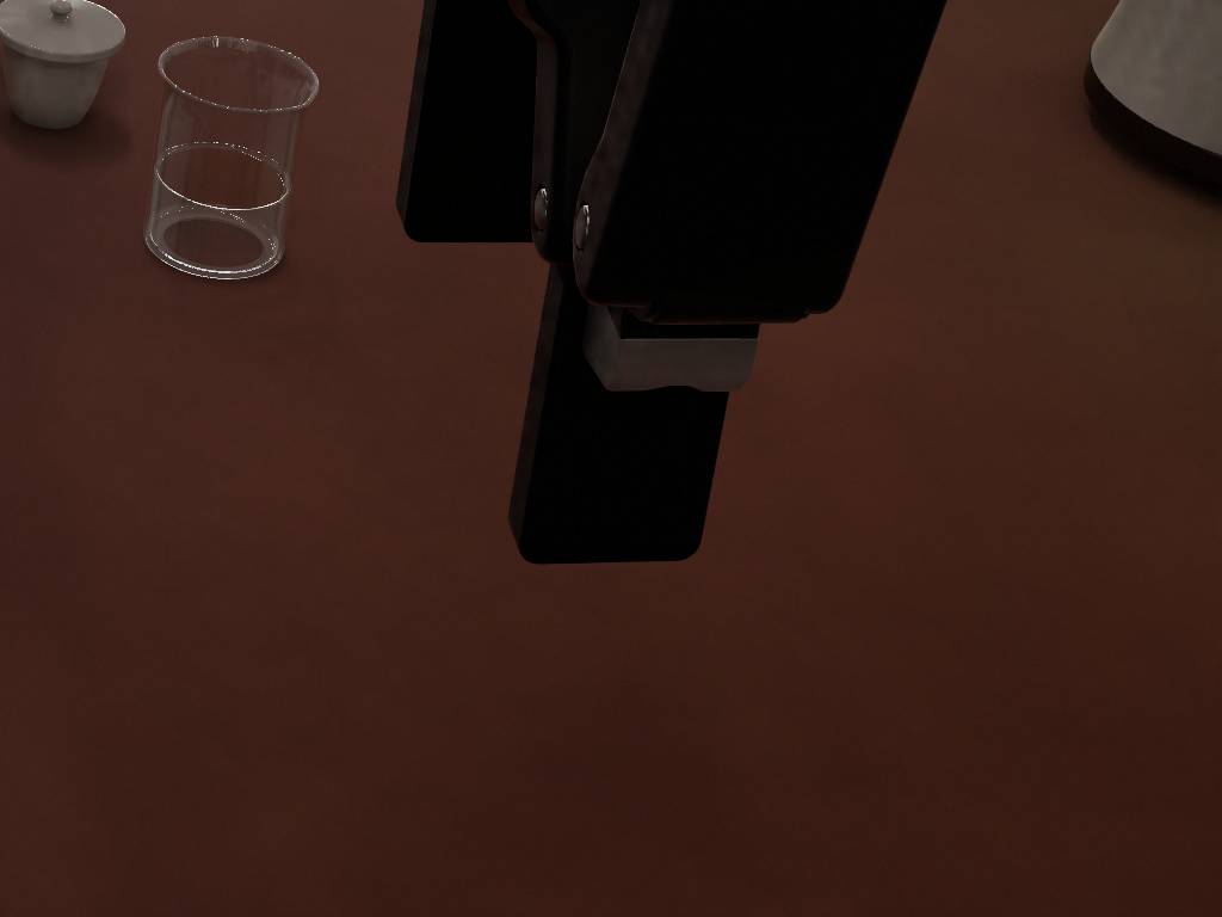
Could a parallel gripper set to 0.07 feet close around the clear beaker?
no
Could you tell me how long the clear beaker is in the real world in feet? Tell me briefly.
I'd say 0.3 feet.
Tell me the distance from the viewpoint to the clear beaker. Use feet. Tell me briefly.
I'd estimate 4.6 feet.
